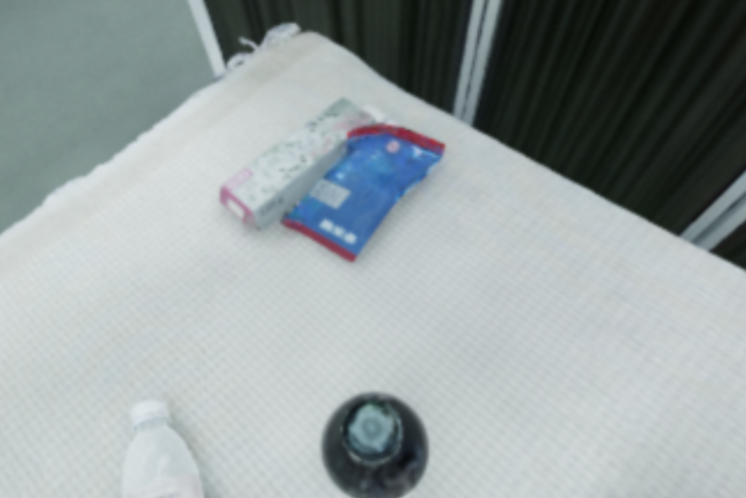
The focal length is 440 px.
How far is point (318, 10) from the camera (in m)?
0.779
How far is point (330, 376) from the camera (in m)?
0.425
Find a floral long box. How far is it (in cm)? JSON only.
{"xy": [262, 184], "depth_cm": 49.4}
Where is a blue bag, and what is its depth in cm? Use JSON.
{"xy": [344, 223], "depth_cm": 48.1}
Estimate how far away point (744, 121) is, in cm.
68.8
